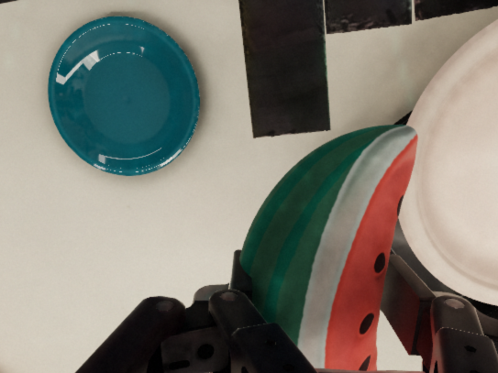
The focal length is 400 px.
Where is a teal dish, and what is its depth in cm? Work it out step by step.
Pixel: (100, 100)
Edges: (123, 16), (123, 175)
Size in the image = 175 - 16 = 159 px
Real size: about 9.8 cm
Depth = focal length * real size / size in the image = 400 * 9.8 / 159 = 24.7 cm
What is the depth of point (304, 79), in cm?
25.3
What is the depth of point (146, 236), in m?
0.290
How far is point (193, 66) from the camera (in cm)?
25.7
